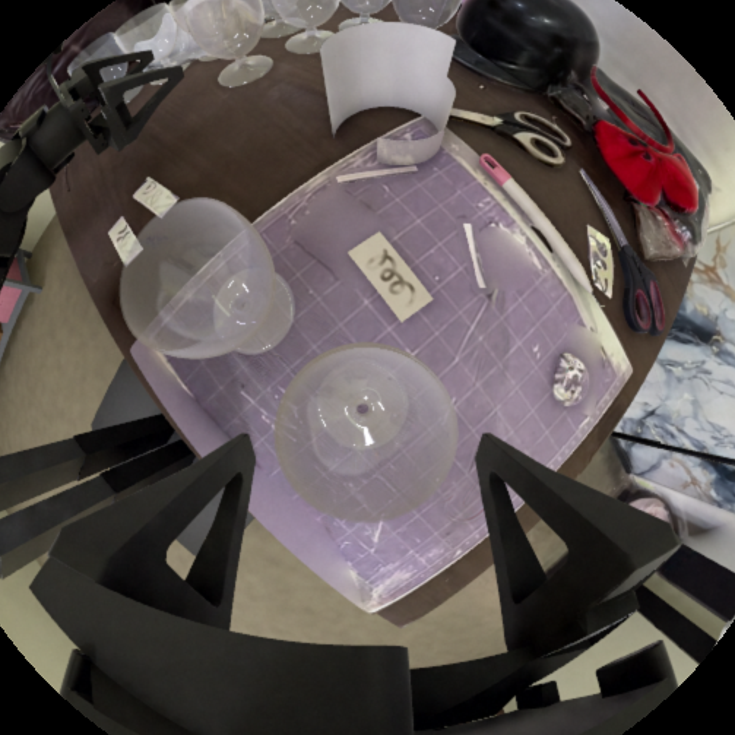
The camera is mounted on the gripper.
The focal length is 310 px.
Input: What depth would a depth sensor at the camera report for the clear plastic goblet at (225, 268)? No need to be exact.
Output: 18 cm
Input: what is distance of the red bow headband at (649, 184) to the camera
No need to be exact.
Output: 19 cm
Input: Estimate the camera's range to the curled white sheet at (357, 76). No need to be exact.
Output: 18 cm
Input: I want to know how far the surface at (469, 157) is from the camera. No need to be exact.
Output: 22 cm
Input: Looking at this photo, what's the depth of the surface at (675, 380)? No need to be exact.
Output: 54 cm
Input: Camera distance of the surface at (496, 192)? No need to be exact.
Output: 22 cm
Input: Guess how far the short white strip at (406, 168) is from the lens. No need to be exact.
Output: 22 cm
